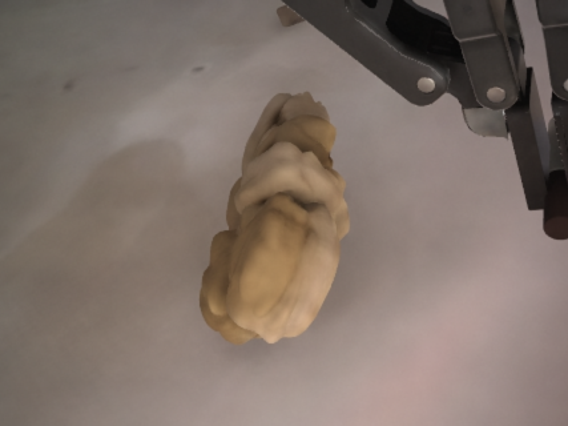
camera distance: point (230, 221) less than point (346, 24)? (yes/no) No
From where this photo was taken, how far away is point (551, 192) in mm? Answer in a sentence. In camera coordinates, point (551, 192) has a depth of 367 mm.
What is the depth value of point (532, 121) in mm? Answer in a sentence. Measured from the camera, point (532, 121) is 354 mm away.
